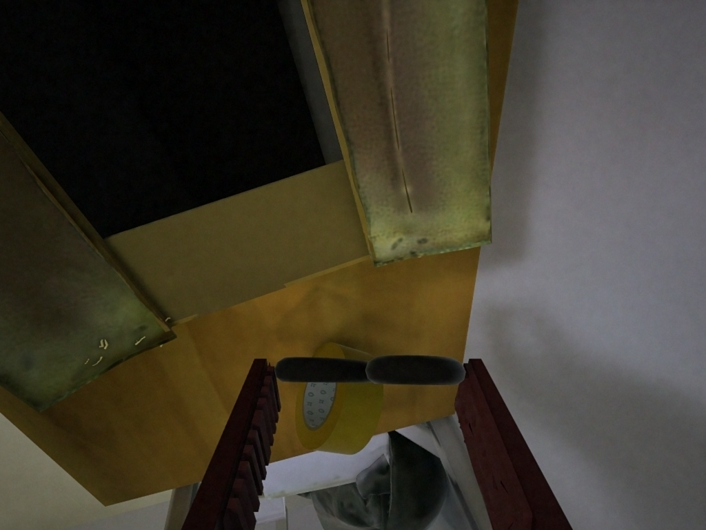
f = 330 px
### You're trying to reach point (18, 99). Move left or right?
Left.

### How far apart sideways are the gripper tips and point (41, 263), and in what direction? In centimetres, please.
14.7cm left.

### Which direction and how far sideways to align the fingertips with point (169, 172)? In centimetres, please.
15.5cm left.

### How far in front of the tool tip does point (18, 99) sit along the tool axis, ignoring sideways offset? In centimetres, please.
About 7.9cm.

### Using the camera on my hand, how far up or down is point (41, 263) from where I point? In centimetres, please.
1.6cm up.

